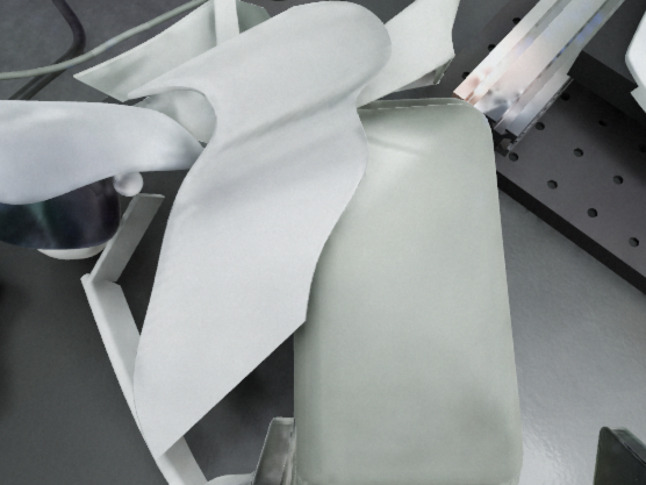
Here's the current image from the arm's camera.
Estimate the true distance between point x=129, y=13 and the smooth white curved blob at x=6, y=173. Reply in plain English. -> Approximately 141.2 centimetres.
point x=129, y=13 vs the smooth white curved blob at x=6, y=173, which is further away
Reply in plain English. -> The more distant is point x=129, y=13.
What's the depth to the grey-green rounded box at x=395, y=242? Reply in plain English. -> It's about 20.0 centimetres away.
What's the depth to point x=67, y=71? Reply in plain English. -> Point x=67, y=71 sits about 134.4 centimetres away.
